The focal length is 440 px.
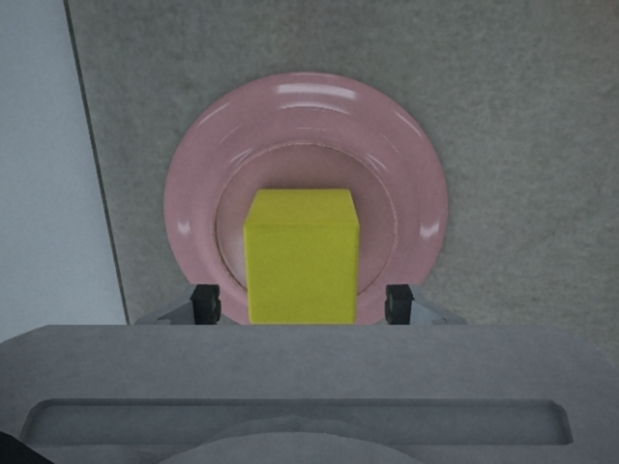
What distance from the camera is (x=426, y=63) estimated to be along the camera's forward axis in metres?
0.27

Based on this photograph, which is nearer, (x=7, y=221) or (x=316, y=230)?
(x=316, y=230)

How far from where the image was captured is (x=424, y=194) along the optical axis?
29.4 centimetres

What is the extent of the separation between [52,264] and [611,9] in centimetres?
45.0

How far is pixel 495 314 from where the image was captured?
33.8cm

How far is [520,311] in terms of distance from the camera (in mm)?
337

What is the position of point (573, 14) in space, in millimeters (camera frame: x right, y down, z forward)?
(157, -129, 260)

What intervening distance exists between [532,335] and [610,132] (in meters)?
0.21

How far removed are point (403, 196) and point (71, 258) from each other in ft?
0.94

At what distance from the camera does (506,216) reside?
1.009 feet

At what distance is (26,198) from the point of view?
0.36 meters

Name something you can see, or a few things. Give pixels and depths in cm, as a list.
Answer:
- yellow block (294, 259): 22.6 cm

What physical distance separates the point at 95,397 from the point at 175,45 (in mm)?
218

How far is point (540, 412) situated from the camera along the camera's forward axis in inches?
4.73

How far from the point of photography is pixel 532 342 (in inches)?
5.69

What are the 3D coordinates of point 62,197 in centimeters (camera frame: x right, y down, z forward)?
(-20.2, -2.8, 35.7)

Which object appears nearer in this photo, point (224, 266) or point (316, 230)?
point (316, 230)

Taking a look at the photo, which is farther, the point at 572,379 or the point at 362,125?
the point at 362,125
